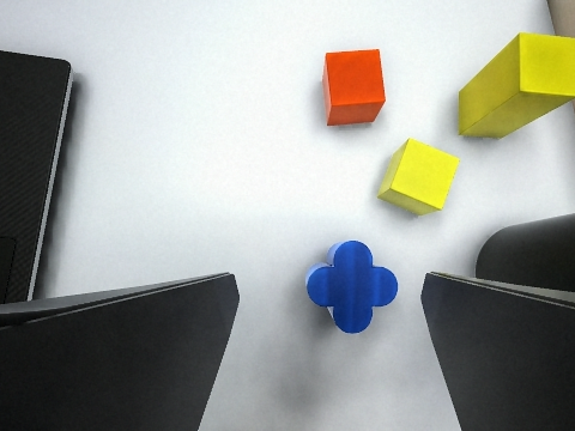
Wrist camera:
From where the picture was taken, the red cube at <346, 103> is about 18cm away.
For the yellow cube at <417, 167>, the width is 4cm.
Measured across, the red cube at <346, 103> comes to 3cm.
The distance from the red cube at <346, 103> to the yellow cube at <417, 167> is 5cm.
